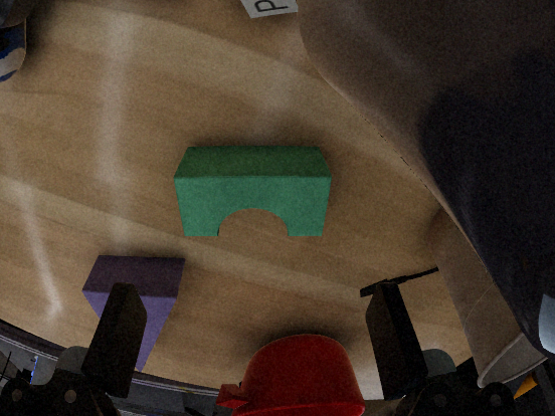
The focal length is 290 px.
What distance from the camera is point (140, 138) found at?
0.493 ft

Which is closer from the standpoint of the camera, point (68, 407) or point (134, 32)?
point (68, 407)

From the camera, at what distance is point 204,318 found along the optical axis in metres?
0.255

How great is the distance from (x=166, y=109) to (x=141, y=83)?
0.066 feet

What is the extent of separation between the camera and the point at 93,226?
0.184m

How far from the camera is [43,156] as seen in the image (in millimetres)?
147

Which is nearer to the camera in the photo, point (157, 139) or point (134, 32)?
point (134, 32)

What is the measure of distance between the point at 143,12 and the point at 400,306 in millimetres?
167

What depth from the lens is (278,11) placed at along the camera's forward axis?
0.103m

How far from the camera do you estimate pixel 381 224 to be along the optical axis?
199mm

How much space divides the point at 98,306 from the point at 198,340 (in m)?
0.132

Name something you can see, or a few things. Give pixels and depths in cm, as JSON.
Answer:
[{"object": "green arch block", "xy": [240, 185], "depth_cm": 13.2}, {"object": "red bowl", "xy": [309, 379], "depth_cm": 22.0}]

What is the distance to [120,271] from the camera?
188 millimetres

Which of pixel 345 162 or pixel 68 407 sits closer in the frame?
pixel 68 407

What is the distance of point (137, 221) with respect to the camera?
184 millimetres

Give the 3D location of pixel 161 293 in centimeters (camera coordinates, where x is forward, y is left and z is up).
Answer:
(17.6, 7.7, -5.7)

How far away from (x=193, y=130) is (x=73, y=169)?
0.288ft

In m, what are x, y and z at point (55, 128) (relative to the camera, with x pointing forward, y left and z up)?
(0.138, 0.135, 0.052)
